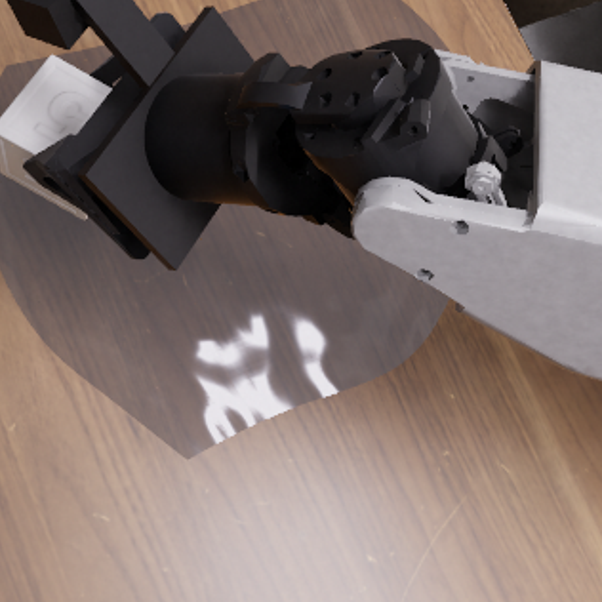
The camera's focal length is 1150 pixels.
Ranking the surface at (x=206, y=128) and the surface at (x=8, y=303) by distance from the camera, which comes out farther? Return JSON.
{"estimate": "surface at (x=8, y=303)"}
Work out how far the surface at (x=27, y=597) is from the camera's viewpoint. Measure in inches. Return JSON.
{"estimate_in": 23.8}
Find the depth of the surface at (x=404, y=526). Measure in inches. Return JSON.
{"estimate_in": 25.5}
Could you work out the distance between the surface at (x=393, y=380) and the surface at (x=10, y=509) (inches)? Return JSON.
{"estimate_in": 8.5}
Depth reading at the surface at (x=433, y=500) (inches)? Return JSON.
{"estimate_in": 25.8}
